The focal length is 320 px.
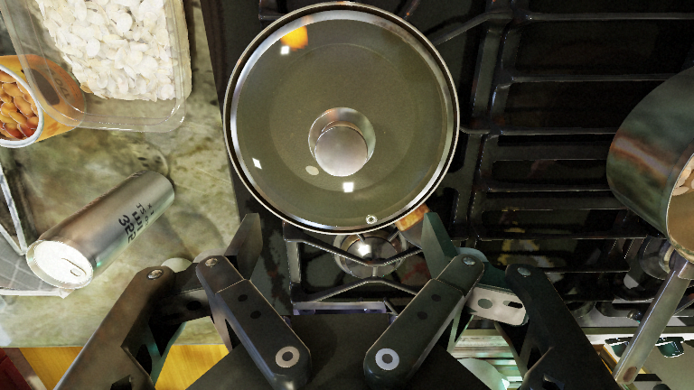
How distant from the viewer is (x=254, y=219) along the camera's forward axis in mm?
157

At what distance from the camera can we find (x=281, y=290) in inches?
19.03

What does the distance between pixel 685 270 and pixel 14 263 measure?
783 millimetres

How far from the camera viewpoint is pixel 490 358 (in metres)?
0.663

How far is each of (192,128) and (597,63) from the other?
454 mm

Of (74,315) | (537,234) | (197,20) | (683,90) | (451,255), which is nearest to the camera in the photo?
(451,255)

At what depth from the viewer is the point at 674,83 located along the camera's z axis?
0.281 m

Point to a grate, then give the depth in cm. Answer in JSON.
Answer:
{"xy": [459, 180], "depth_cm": 37.2}

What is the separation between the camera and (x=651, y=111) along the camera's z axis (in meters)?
0.283

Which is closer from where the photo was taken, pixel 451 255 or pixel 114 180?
pixel 451 255

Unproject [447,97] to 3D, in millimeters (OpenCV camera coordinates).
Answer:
(83, -80, 263)

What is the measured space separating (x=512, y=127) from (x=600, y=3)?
146mm

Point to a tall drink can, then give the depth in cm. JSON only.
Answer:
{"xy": [83, 246], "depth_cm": 27.2}

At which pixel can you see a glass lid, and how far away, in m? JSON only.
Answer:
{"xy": [322, 116], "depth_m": 0.256}

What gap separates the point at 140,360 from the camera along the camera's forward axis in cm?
10.4

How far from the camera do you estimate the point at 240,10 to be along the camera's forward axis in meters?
0.317

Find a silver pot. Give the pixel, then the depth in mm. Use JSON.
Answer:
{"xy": [645, 171], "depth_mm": 278}

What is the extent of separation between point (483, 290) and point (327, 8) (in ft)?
0.738

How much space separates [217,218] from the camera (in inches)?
16.89

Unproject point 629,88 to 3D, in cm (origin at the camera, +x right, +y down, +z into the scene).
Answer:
(31.1, -11.8, 35.4)

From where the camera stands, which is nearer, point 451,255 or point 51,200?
point 451,255
